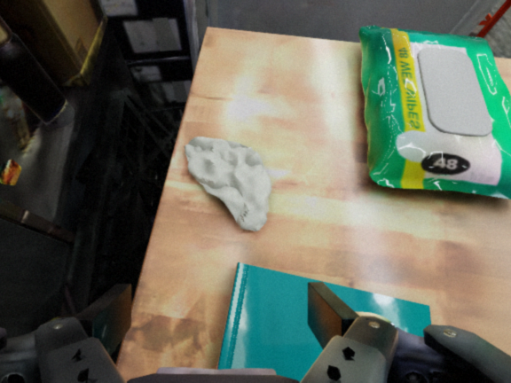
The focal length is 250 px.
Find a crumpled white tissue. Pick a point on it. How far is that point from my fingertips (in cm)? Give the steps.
Where the fingertips would meet: at (220, 291), depth: about 13.8 cm
Crumpled white tissue: at (236, 180), depth: about 26.1 cm
Ahead = object depth - fingertip depth = 26.1 - 13.8 = 12.3 cm
Right of the fingertips: about 1.5 cm
Down from the fingertips: about -6.5 cm
Total distance = sqrt(ahead^2 + right^2 + down^2) = sqrt(12.3^2 + 1.5^2 + (-6.5)^2) = 14.0 cm
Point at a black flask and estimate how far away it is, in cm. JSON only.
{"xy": [20, 74], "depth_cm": 45.4}
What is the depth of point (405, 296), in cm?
23.0
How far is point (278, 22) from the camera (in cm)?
114.4
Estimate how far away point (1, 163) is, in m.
0.55
